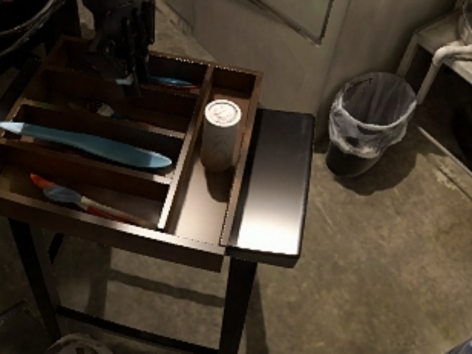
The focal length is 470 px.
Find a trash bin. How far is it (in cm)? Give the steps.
Pixel: (390, 100)
Edge pixels: (350, 177), (385, 72)
Size in pixels = √((385 − 350)² + (177 − 72)²) = 111 px
True size ≈ 35.6 cm
Distance from the camera = focal length × true size / size in pixels = 470 × 35.6 / 111 = 150.7 cm
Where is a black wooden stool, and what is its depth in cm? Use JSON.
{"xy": [265, 226], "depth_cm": 54.1}
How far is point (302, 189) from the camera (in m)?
0.57
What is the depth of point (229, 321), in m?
0.70
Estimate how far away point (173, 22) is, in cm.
192.2
